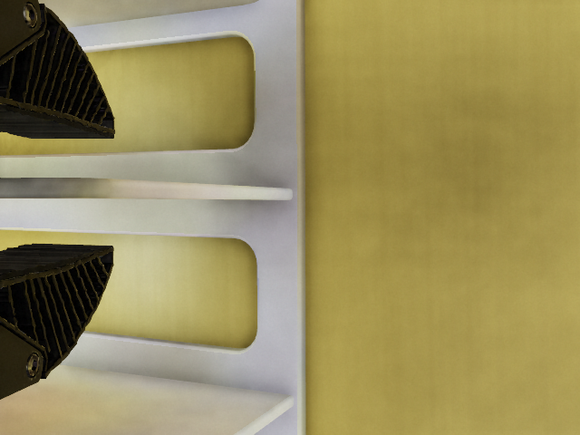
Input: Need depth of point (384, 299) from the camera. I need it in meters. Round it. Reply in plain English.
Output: From the viewpoint of this photo, point (384, 299) is 0.26 meters away.
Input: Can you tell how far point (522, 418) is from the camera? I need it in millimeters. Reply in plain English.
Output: Point (522, 418) lies at roughly 244 millimeters from the camera.
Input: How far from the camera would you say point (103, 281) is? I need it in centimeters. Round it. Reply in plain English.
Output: The distance from the camera to point (103, 281) is 19 centimeters.
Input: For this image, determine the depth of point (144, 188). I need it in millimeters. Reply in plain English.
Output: The distance from the camera to point (144, 188) is 183 millimeters.
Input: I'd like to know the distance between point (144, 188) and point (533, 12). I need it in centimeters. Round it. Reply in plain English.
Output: Measured point to point, point (144, 188) and point (533, 12) are 15 centimeters apart.
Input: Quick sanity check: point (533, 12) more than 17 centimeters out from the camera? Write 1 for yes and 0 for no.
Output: 1
